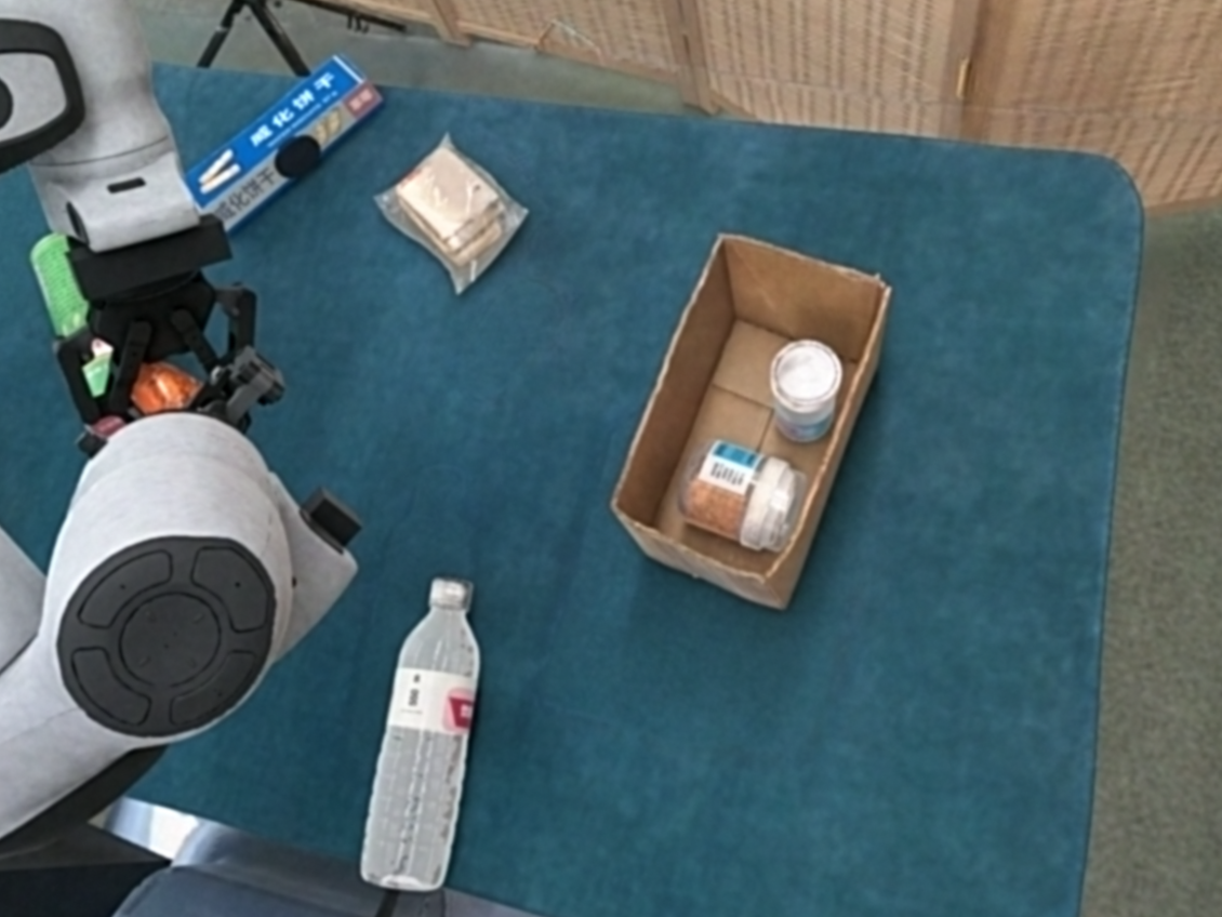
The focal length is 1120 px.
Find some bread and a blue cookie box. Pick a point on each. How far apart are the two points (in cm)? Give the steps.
Bread: pixel (438, 214), depth ≈ 101.1 cm
Blue cookie box: pixel (333, 108), depth ≈ 107.7 cm
Difference across the image ≈ 15.7 cm
Depth difference = 107.7 − 101.1 = 6.6 cm
Distance = √(difference across the image² + depth difference²) = √(15.7² + 6.6²) = 17.0 cm
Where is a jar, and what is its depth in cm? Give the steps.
Pixel: (713, 470)
Opposite edges: (704, 528), (733, 445)
Span in pixels = √((733 − 704)² + (528 − 445)²) = 88 px
Actual span ≈ 6.8 cm
Depth = focal length × actual span ÷ span in pixels = 1120 × 6.8 ÷ 88 = 86.5 cm
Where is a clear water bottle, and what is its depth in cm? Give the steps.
Pixel: (411, 855)
Opposite edges: (399, 888), (449, 606)
Span in pixels = √((449 − 399)² + (888 − 606)²) = 286 px
Actual span ≈ 20.0 cm
Depth = focal length × actual span ÷ span in pixels = 1120 × 20.0 ÷ 286 = 78.3 cm
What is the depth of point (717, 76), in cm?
184.5
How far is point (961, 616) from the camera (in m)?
0.853
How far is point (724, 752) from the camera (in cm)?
84.7
